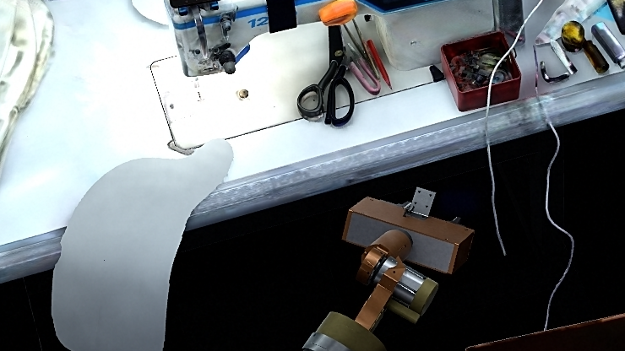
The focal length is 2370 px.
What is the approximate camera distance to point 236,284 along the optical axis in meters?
4.183

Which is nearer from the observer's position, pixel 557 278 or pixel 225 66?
pixel 225 66

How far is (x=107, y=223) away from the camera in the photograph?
10.991 feet

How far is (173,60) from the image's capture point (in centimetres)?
353.4

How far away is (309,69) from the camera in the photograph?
11.480 feet

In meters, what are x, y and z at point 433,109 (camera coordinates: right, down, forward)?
(0.175, -0.096, 3.433)

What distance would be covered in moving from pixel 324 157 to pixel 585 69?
40.5 centimetres

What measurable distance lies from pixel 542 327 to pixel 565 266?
0.115 m

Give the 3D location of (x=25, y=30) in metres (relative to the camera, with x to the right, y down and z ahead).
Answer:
(-0.432, -0.218, 3.579)

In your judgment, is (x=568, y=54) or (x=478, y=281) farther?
(x=478, y=281)

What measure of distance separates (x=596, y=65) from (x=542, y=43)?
93mm

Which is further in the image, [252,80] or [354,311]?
[354,311]

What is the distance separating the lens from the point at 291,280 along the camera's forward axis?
4039mm

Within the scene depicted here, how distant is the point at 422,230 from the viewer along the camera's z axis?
10.197 feet

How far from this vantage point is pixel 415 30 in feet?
11.203

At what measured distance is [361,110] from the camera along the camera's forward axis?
3443mm

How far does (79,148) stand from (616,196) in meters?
1.178
